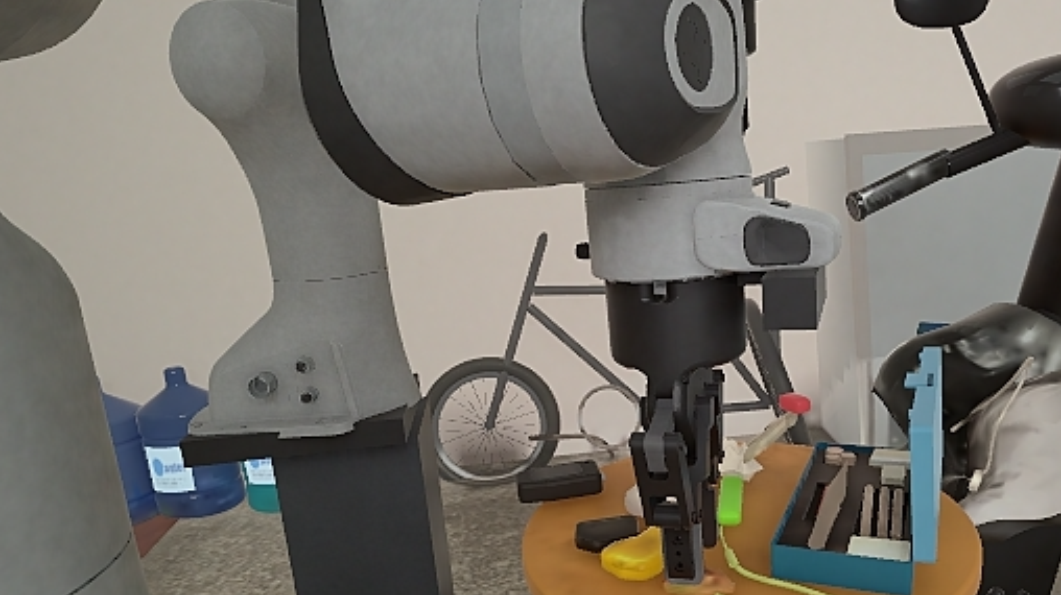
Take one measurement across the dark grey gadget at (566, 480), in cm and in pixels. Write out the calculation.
Physical size: about 6.7 cm
Edge pixels: (516, 488), (603, 475)
Size in pixels = sqrt((603 - 516)^2 + (488 - 475)^2) = 88 px
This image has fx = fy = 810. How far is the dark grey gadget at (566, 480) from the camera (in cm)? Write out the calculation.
Depth = focal length * physical size / size in pixels = 810 * 6.7 / 88 = 61.7 cm
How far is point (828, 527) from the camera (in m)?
0.509
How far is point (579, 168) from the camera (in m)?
0.319
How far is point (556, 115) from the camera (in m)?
0.298
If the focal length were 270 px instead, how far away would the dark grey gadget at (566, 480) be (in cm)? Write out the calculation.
Depth = focal length * physical size / size in pixels = 270 * 6.7 / 88 = 20.6 cm
